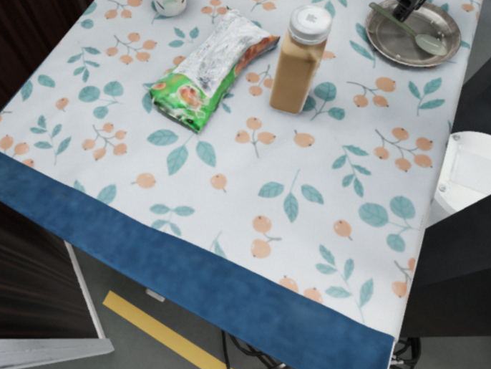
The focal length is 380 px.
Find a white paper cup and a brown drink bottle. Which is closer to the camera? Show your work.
White paper cup: at (167, 2), depth ≈ 61.6 cm
Brown drink bottle: at (285, 86), depth ≈ 49.2 cm
Comparison: 49.2 < 61.6
Closer: brown drink bottle
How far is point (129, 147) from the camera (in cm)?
53.2
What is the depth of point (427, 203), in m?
0.476
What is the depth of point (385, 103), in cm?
54.3
